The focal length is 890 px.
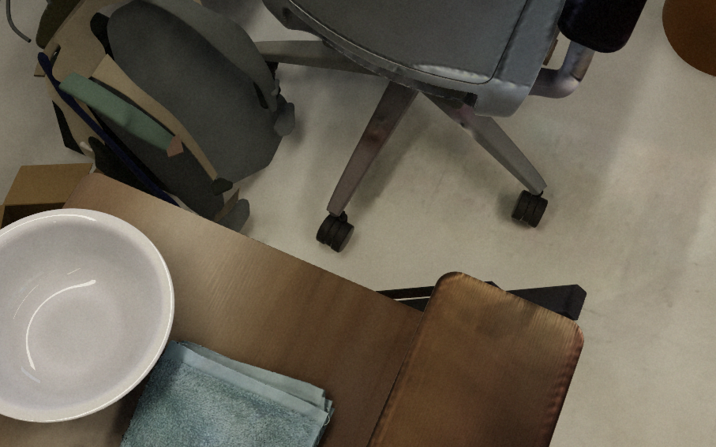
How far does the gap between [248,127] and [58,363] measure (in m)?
0.909

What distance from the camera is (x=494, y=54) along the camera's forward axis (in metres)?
1.256

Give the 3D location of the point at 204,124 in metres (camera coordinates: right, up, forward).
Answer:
(-0.279, 0.180, 1.625)

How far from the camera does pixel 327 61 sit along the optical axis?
1.741 metres

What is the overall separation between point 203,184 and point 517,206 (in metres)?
0.606

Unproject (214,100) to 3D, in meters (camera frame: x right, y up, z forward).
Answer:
(-0.265, 0.227, 1.642)

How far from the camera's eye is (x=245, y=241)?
3.100 ft

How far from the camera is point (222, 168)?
166.6 cm

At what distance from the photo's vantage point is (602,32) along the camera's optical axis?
117.1 cm

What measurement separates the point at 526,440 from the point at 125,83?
876mm

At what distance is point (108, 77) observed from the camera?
1351 mm

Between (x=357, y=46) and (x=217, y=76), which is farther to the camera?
(x=217, y=76)

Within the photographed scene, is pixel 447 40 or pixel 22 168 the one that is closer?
pixel 447 40

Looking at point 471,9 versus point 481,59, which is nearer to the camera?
point 471,9

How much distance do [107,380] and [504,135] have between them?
103.1 centimetres

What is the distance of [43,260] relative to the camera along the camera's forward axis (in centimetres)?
89.2

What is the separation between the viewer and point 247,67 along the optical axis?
157.2cm
